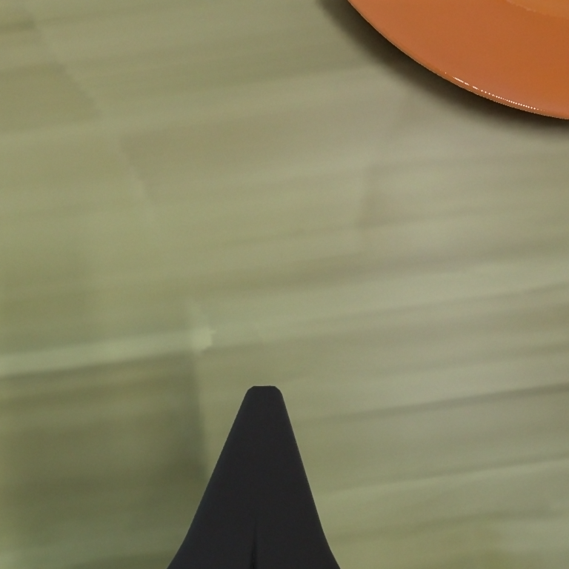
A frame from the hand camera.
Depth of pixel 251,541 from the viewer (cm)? 6.6 cm
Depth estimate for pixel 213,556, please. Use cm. 6.4 cm
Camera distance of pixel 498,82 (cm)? 19.2 cm
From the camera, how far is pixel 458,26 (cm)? 19.5 cm
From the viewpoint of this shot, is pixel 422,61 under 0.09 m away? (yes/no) No
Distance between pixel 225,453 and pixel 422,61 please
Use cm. 15.3 cm
